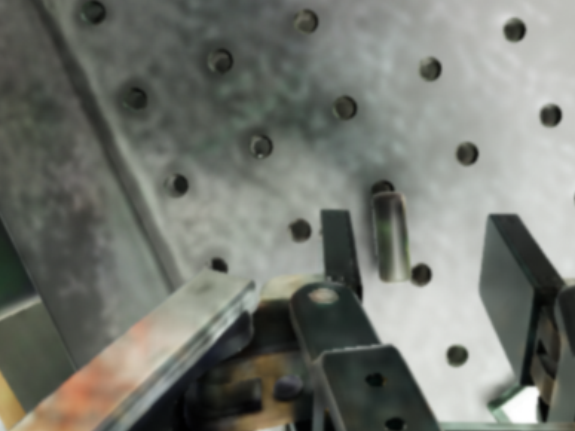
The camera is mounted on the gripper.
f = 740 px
Please estimate how far the small dark cylinder at (388,259) lies from point (489,428).
=> 9.7 cm.
Please estimate how far point (101,55) lies from point (424,259).
=> 10.4 cm.
Please estimate how far point (280,152) lies from point (543,345).
=> 9.3 cm.
